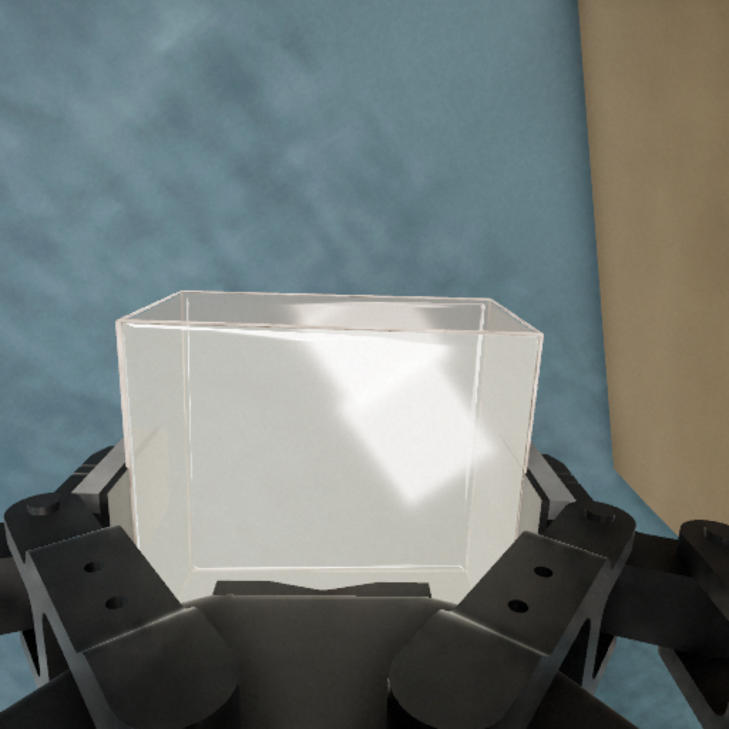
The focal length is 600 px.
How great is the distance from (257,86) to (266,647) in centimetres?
23.6

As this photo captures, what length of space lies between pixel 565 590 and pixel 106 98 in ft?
0.854

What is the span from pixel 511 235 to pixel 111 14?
0.189m

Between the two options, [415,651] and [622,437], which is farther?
[622,437]

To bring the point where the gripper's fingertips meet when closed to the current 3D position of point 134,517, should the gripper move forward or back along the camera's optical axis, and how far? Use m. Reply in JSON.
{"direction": "back", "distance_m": 0.030}

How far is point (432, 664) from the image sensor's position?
0.061m

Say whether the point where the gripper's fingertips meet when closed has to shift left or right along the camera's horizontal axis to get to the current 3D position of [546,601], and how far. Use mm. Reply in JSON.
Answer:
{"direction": "right", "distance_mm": 31}

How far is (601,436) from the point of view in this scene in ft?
0.972

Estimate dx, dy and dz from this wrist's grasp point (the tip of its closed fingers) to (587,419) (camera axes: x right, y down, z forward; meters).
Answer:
(0.117, 0.002, 0.140)

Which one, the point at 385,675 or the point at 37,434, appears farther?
the point at 37,434

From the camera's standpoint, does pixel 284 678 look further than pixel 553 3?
No

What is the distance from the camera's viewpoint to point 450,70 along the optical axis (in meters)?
0.253

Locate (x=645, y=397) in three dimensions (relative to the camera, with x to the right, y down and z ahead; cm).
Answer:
(11.5, 1.4, 24.7)

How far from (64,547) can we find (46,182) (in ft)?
0.741

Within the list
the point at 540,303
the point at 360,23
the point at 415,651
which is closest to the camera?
the point at 415,651

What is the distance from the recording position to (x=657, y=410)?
23.9 centimetres

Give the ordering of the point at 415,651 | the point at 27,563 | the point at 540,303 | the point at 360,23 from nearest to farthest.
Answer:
the point at 415,651 → the point at 27,563 → the point at 360,23 → the point at 540,303

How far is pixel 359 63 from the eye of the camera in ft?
0.823

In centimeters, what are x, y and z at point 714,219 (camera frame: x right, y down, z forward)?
(10.2, -4.2, 17.6)

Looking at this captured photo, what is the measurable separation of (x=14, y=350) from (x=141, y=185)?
9.7 cm

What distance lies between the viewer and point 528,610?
7.3cm

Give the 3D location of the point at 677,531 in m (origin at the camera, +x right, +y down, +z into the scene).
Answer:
(0.125, 0.067, 0.242)

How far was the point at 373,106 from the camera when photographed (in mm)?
255

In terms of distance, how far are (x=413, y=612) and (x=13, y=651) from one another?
0.326 m

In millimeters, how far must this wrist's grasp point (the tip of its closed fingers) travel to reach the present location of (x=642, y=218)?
150

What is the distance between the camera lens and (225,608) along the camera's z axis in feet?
0.264

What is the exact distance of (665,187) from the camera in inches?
7.87
